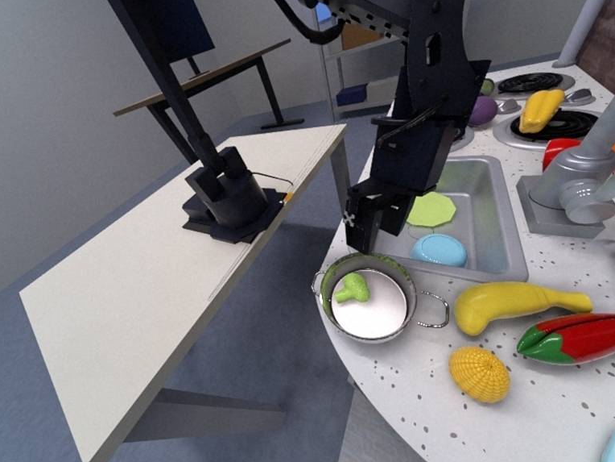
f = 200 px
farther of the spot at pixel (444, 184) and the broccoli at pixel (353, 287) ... The spot at pixel (444, 184).
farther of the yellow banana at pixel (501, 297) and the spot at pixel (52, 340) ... The spot at pixel (52, 340).
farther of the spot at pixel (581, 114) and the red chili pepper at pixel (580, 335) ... The spot at pixel (581, 114).
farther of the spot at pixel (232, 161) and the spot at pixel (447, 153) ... The spot at pixel (232, 161).
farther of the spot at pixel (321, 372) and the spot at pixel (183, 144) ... The spot at pixel (183, 144).
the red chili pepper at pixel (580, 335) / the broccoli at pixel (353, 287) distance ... 0.169 metres.
